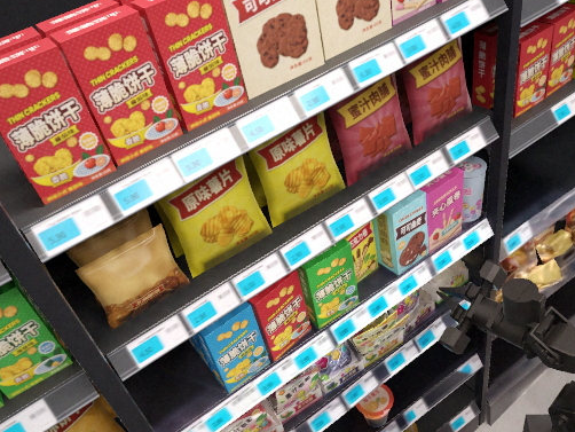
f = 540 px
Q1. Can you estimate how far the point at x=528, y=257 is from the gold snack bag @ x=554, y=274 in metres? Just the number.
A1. 0.073

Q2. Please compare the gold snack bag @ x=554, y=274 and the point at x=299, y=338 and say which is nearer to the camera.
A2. point at x=299, y=338

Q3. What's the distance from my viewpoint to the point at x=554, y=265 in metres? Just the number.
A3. 1.364

